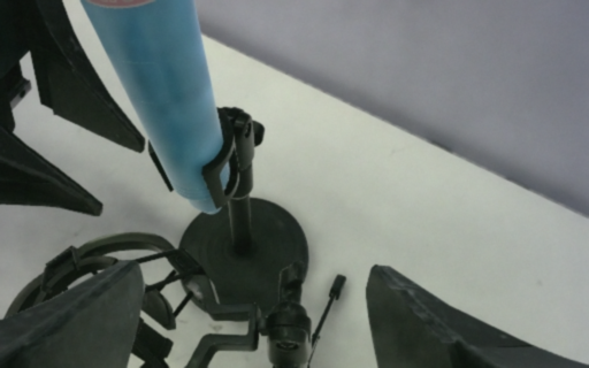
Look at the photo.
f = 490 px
Depth of the spot at pixel (270, 146) from the viewer?
Answer:
Approx. 512 millimetres
Find the difference in distance from the camera, the spot at pixel (321, 17) versus the spot at pixel (96, 289).
Answer:
Approx. 383 millimetres
Let me know the depth of the black microphone stand at (298, 342).
Answer:
Approx. 201 millimetres
The spot at pixel (159, 208) and the spot at pixel (529, 347): which one is nearer to the camera?
Answer:
The spot at pixel (529, 347)
